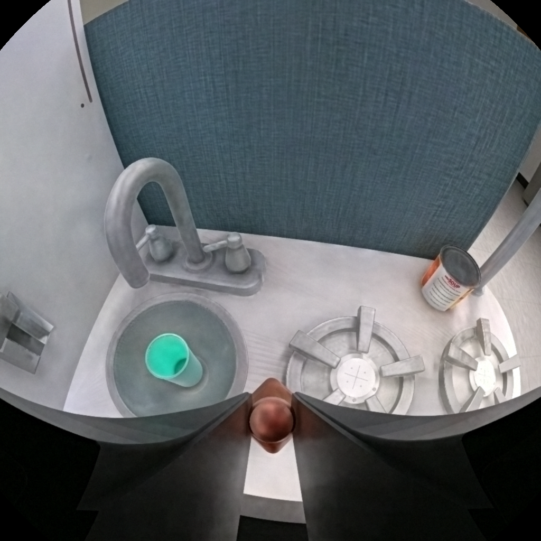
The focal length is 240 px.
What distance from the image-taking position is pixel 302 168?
22.8cm

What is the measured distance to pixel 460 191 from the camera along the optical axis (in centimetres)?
19.7

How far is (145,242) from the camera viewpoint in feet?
0.782

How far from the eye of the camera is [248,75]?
157 mm

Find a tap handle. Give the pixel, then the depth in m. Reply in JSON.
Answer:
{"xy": [233, 261], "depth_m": 0.246}

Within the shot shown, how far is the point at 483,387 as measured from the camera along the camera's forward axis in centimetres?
16.9

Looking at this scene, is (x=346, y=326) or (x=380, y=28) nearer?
(x=380, y=28)

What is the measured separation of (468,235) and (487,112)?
167mm

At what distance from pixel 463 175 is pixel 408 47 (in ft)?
0.463

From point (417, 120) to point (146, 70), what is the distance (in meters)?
0.256

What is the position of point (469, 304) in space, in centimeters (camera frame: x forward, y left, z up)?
(24.5, -26.9, -4.5)

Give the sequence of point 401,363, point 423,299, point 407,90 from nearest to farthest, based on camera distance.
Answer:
point 407,90, point 401,363, point 423,299

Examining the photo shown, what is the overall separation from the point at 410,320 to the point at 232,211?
25.1 centimetres

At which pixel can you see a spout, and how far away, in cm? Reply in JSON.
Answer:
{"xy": [168, 176], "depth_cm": 16.7}

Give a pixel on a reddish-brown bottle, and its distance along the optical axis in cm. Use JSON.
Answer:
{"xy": [268, 423], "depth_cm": 6.0}

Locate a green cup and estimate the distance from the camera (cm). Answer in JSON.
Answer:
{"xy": [168, 349], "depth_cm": 24.4}

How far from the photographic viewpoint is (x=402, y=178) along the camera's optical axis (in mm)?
209

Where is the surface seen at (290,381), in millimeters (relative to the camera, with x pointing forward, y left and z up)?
(197, -18, -98)

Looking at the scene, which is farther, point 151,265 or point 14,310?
point 151,265

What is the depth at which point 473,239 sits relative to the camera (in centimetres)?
24.1

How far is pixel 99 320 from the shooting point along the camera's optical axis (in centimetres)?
23.8

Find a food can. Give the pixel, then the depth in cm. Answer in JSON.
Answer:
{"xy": [448, 292], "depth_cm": 21.7}
